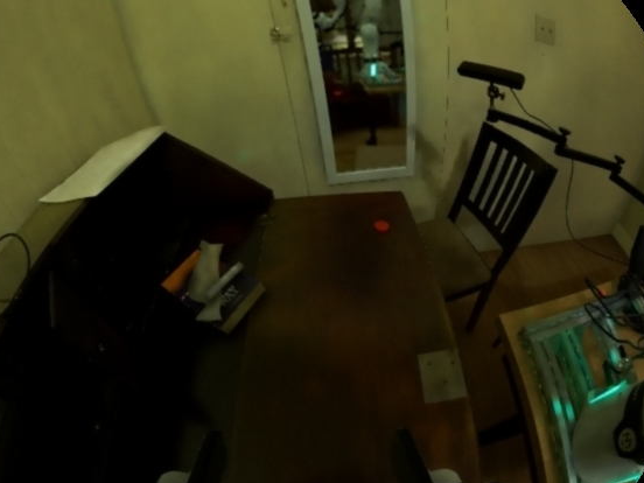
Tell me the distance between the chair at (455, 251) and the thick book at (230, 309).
81.4 centimeters
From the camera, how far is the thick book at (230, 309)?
42.7 centimeters
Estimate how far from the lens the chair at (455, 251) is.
93.4 centimeters
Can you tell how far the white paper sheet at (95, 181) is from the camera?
38.1 centimeters
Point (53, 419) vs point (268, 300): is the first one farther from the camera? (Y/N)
N
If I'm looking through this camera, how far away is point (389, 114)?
96.8 centimeters
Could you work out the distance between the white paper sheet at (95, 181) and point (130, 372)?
34.0 centimeters
